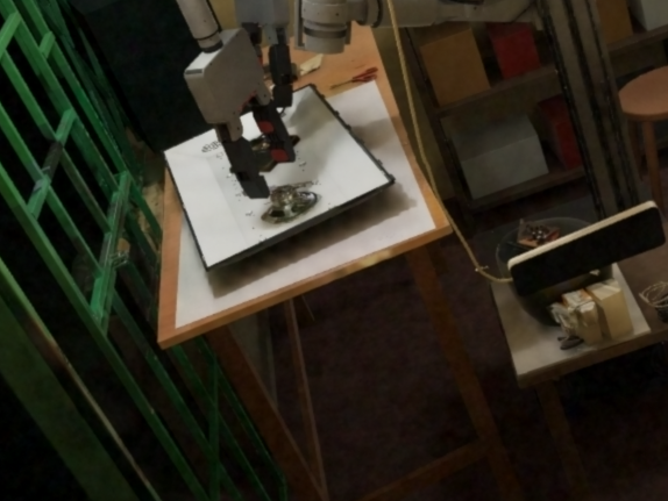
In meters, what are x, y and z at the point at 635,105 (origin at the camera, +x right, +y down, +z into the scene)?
(0.878, -0.426, 3.136)

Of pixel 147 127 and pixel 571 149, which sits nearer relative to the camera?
pixel 147 127

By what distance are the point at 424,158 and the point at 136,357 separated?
1.663m

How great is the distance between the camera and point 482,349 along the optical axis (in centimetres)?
341.5

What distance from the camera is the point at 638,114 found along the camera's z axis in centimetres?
308.8

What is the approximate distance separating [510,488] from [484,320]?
3.113ft

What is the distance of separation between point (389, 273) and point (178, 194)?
162.5 cm

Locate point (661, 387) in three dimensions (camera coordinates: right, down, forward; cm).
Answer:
(91.0, 37.8, 292.0)

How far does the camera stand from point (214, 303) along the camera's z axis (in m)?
2.200

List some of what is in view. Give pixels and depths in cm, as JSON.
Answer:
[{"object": "television back cabinet", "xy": [249, 251], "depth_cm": 219.1}]

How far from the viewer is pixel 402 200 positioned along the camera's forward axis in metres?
2.285

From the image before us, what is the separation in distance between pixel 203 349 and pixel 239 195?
0.561 metres

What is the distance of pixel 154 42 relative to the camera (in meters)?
2.955

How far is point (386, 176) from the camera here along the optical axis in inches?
88.08

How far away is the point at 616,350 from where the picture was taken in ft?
7.042

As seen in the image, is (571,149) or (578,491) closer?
(578,491)

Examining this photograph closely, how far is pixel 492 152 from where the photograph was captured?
3984 mm
